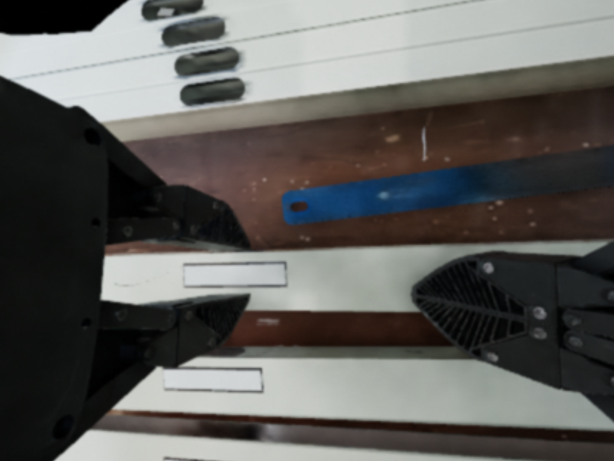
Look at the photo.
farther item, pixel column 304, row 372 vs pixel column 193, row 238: pixel column 304, row 372
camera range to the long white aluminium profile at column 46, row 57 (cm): 21.2
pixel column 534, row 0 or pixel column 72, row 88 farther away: pixel column 72, row 88
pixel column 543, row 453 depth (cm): 17.9
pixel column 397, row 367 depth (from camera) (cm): 18.2
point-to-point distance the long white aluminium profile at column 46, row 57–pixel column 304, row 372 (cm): 27.8
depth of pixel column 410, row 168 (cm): 19.6
